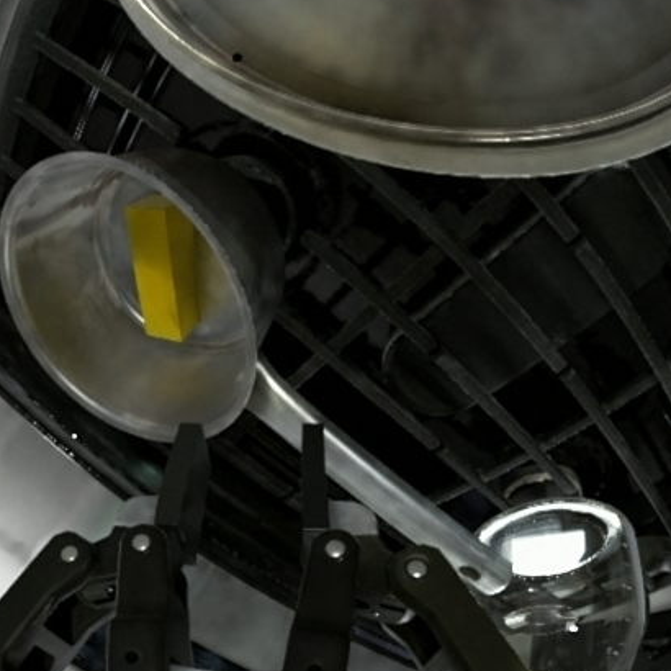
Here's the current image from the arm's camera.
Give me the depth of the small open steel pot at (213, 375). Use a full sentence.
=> In camera coordinates, the small open steel pot at (213, 375) has a depth of 246 mm.
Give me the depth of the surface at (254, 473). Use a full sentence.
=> In camera coordinates, the surface at (254, 473) has a depth of 353 mm.
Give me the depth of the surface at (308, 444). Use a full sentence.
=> In camera coordinates, the surface at (308, 444) has a depth of 120 mm.
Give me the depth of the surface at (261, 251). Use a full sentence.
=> In camera coordinates, the surface at (261, 251) has a depth of 189 mm.
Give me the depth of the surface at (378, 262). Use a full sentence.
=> In camera coordinates, the surface at (378, 262) has a depth of 294 mm.
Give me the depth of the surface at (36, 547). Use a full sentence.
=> In camera coordinates, the surface at (36, 547) has a depth of 221 mm.
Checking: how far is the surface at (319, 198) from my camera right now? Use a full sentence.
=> The camera is separated from the surface at (319, 198) by 275 mm.
